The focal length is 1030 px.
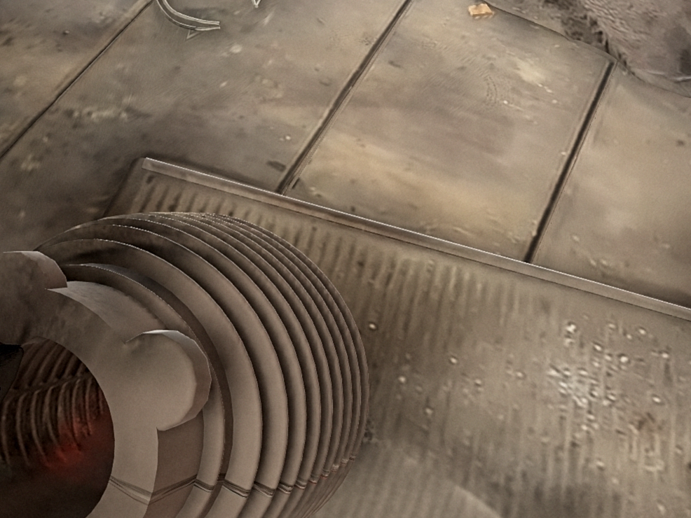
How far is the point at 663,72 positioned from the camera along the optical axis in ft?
2.138

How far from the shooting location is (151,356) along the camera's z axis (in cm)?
28.6

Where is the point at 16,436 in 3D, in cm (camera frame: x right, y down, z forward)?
(-10.9, 5.9, 34.2)

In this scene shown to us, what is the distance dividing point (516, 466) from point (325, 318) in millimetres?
147

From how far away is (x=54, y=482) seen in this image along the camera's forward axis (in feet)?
1.126

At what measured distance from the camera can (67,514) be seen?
326 millimetres

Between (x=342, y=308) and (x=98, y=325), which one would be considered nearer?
(x=98, y=325)

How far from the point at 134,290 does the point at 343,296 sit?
195mm

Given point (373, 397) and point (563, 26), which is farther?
point (563, 26)

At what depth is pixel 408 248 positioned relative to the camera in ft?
1.730

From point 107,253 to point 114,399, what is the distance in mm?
59

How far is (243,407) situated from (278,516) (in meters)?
0.050

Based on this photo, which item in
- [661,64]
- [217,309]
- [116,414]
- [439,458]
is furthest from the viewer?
[661,64]

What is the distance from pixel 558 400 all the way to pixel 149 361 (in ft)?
0.839

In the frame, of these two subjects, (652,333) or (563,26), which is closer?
(652,333)

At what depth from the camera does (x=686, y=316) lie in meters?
0.528

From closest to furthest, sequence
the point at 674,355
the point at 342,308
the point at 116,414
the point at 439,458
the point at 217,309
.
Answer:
the point at 116,414 < the point at 217,309 < the point at 342,308 < the point at 439,458 < the point at 674,355

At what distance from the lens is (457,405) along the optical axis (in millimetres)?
475

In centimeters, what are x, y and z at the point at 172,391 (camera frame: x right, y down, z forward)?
(-4.8, 3.7, 28.4)

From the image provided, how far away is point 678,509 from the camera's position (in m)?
0.461

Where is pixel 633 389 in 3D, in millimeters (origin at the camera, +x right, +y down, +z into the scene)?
(140, 64, 497)

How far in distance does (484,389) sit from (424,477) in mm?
57

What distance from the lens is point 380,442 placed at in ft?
1.498
